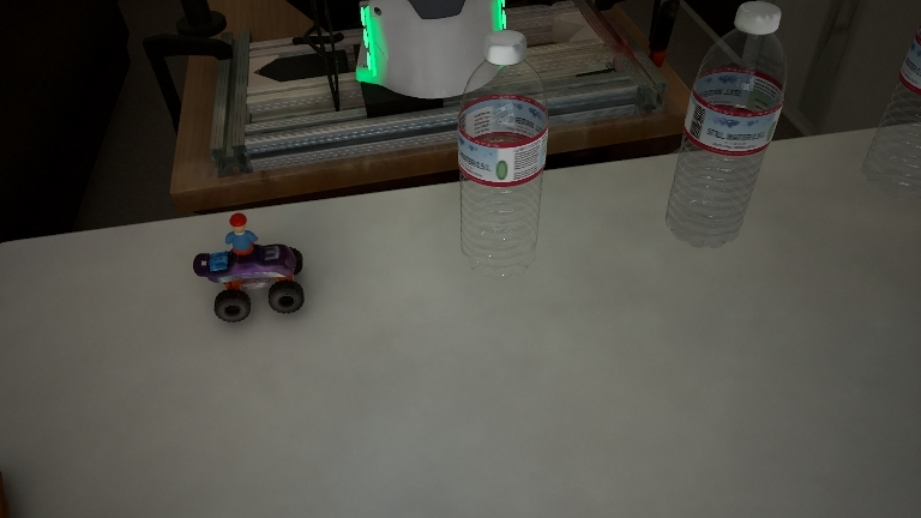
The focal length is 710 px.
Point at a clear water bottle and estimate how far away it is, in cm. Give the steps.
Pixel: (745, 90)
Opposite edges: (683, 127), (767, 146)
Apparent size = sqrt((767 - 683)^2 + (146 - 127)^2) = 86 px
True size ≈ 6.1 cm
Distance = focal length * true size / apparent size = 710 * 6.1 / 86 = 50.4 cm
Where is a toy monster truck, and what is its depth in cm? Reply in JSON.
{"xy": [282, 296], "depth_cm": 55.1}
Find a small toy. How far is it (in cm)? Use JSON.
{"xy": [241, 241], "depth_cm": 52.9}
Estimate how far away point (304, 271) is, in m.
0.59
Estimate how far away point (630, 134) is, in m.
0.83
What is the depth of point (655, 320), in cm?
53.9
